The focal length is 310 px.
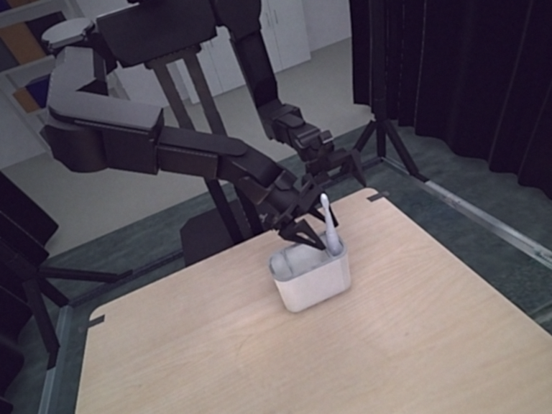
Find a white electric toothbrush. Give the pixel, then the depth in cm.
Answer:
(334,243), 57.4 cm

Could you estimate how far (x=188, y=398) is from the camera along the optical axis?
550mm

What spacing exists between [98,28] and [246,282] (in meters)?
0.70

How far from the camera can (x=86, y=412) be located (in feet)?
1.89

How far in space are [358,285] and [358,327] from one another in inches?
3.61

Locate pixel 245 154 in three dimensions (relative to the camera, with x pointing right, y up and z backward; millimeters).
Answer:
(-56, 96, -561)

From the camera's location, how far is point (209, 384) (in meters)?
0.56

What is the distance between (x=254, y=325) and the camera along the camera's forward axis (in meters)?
0.63

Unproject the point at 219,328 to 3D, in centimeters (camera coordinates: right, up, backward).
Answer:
(-11.8, -25.3, -64.3)

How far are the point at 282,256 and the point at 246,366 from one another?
213 millimetres

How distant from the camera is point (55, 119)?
0.48 metres

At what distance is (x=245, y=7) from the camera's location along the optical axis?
77.5 centimetres

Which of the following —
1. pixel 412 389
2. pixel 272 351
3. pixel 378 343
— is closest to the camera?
pixel 412 389

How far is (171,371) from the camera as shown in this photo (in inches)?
23.50

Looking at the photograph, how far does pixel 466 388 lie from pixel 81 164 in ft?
2.31

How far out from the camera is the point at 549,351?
0.47 meters

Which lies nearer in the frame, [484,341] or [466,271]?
[484,341]

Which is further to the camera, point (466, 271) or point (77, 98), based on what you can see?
point (466, 271)
